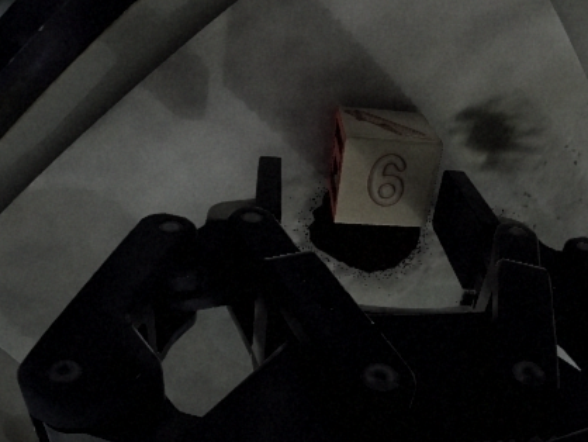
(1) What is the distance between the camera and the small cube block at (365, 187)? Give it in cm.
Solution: 16.0 cm
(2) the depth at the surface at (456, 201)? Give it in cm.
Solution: 15.6 cm
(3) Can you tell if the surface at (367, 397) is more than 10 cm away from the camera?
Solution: no
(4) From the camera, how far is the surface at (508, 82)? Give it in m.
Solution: 0.174 m
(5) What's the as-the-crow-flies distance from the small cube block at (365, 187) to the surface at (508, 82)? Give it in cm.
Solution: 6.8 cm
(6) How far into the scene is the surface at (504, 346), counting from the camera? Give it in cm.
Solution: 8.5 cm
